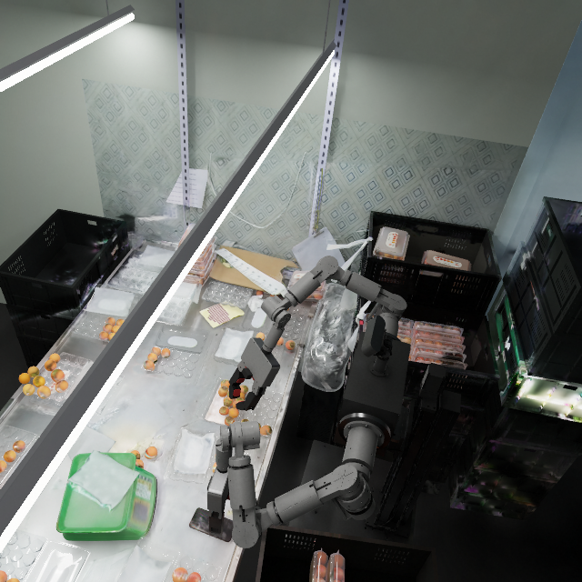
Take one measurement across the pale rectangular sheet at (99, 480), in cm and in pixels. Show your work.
Real span ≈ 13.3 cm
Opposite edges: (91, 493), (114, 461)
Span in the image = √((114 − 91)² + (493 − 461)²) = 39 px
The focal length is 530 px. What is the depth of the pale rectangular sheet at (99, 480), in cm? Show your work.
Depth = focal length × real span ÷ span in the image = 530 × 13.3 ÷ 39 = 180.7 cm
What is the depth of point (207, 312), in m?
2.697
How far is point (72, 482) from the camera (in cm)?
185.1
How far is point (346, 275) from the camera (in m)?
2.080
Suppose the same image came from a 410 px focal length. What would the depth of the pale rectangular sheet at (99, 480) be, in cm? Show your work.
Depth = focal length × real span ÷ span in the image = 410 × 13.3 ÷ 39 = 139.8 cm
